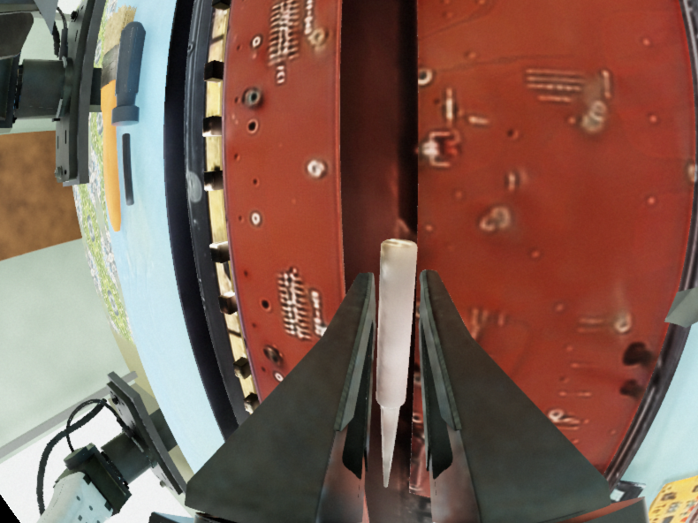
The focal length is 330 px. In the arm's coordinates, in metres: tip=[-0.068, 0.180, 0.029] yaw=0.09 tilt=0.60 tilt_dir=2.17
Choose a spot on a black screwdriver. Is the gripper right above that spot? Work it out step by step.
Black screwdriver: pixel (132, 68)
Where the gripper would land: (400, 279)
Gap right in the picture ≈ -0.185 m
Gap up in the picture ≈ 0.112 m
Picture right, in the arm's axes = (cos(yaw), sin(yaw)) = (cos(0.09), sin(0.09)) = (0.996, 0.090)
Picture up, in the arm's axes = (-sin(yaw), cos(yaw)) = (-0.090, 0.996)
Move = gap right × picture right + gap up × picture up = -0.185 × (0.996, 0.090) + 0.112 × (-0.090, 0.996) = (-0.194, 0.095) m
New position = tip + move = (-0.068, 0.180) + (-0.194, 0.095) = (-0.262, 0.275) m
Distance to move = √((-0.194)² + 0.095²) = 0.216 m
Lined up (within 0.02 m)? 0.216 ≥ 0.02, so no
